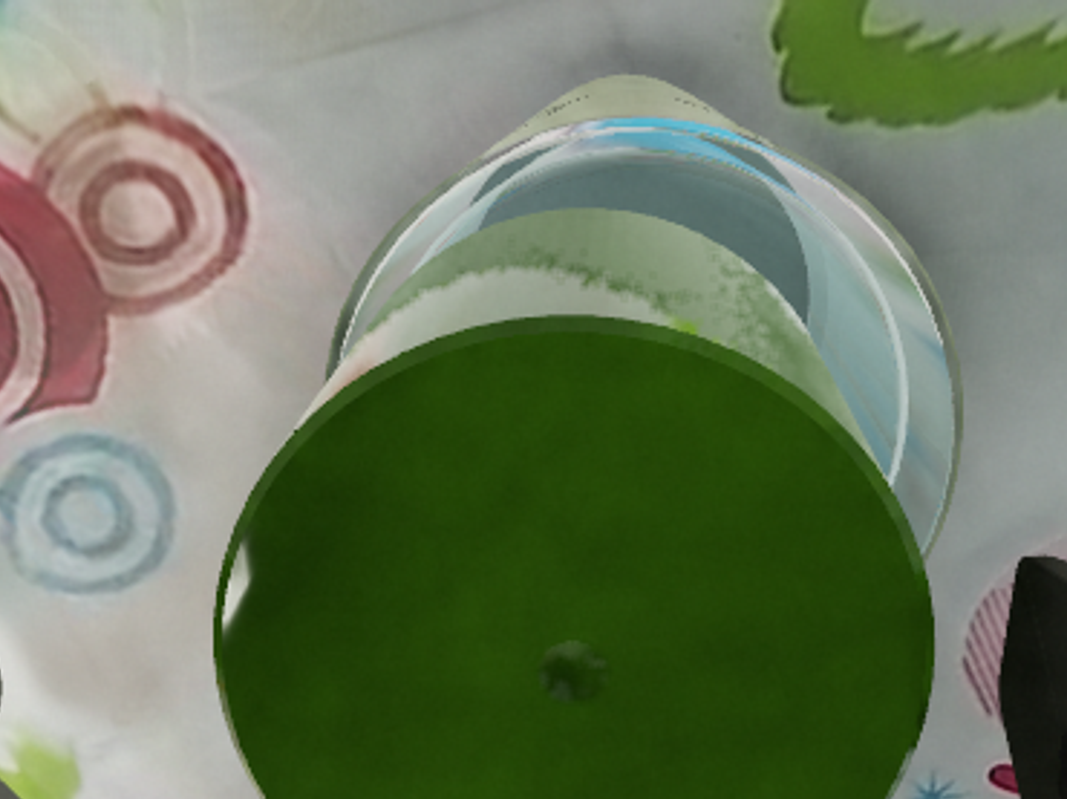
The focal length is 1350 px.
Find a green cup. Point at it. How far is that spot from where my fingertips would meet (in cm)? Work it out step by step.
Where the fingertips would meet: pixel (498, 622), depth ≈ 11.1 cm
Green cup: pixel (503, 445), depth ≈ 9.0 cm
Forward = object depth - fingertip depth = 9.0 - 11.1 = -2.1 cm
Right of the fingertips ≈ 0.2 cm
Down from the fingertips ≈ -1.5 cm
Distance = √(forward² + right² + down²) = √((-2.1)² + 0.2² + (-1.5)²) = 2.6 cm
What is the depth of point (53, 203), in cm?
20.4
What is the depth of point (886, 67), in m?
0.196
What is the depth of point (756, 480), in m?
0.091
